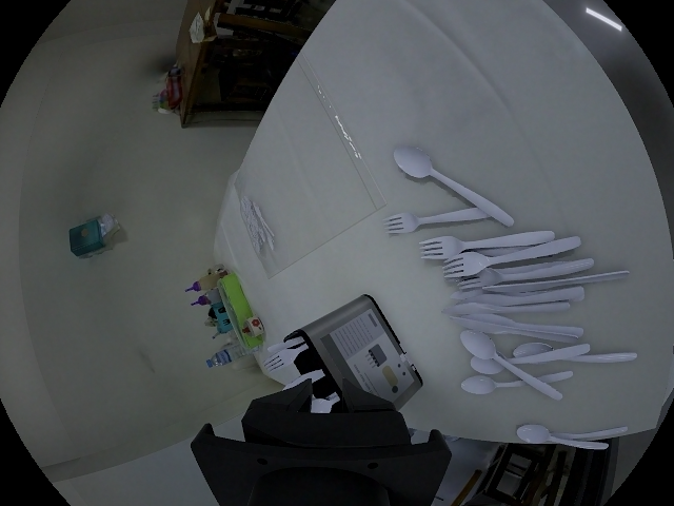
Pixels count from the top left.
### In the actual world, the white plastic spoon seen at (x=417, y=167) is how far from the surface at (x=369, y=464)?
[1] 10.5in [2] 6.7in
[1] 10.5in

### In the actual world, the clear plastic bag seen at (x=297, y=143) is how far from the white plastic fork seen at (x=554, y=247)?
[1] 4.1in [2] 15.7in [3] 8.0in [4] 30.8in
[2] 15.7in

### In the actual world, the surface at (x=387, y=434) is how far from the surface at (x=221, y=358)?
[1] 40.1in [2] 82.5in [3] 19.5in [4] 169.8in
[1] 40.1in

